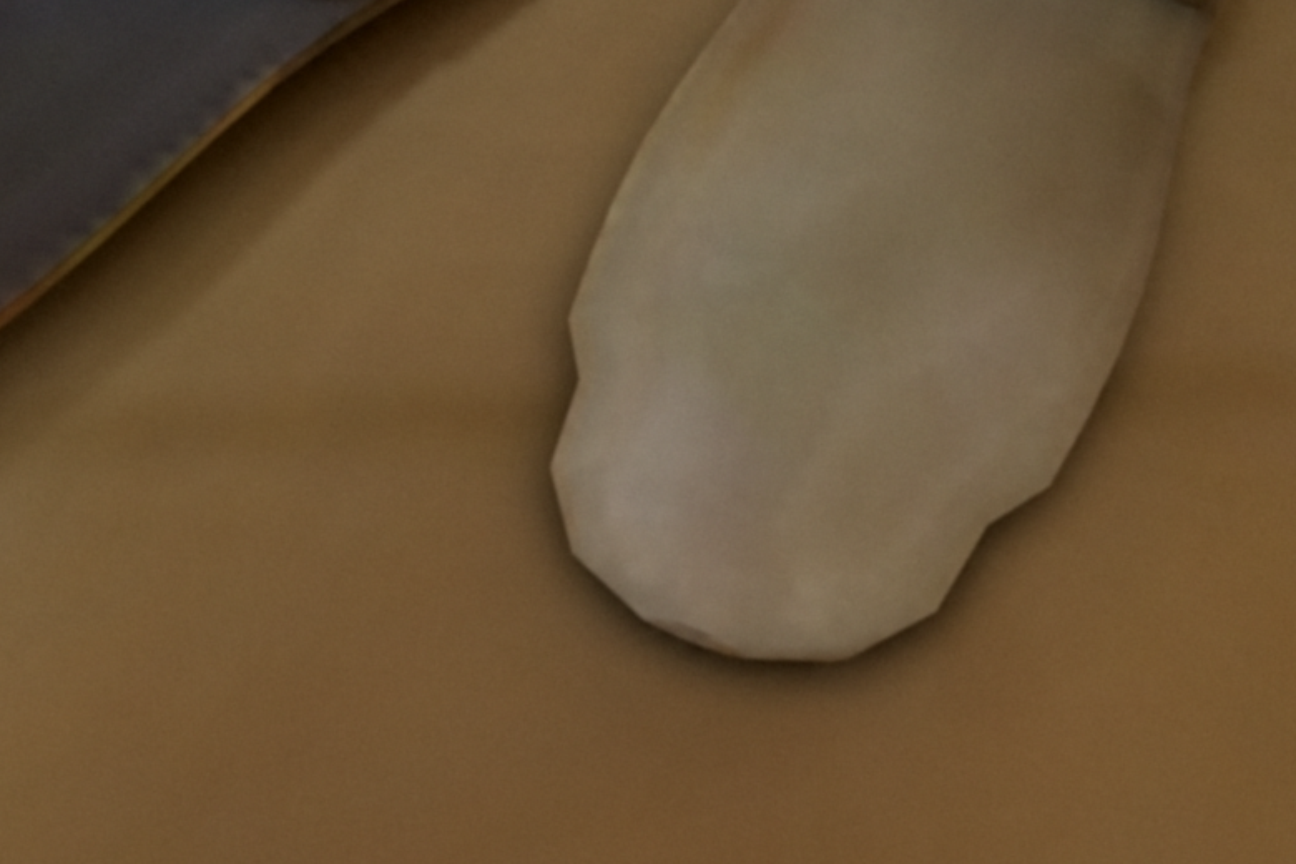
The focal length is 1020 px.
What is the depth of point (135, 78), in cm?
12.6
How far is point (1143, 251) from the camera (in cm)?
13.5
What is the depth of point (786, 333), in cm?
11.6
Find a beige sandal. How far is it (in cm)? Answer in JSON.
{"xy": [768, 426], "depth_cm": 11.1}
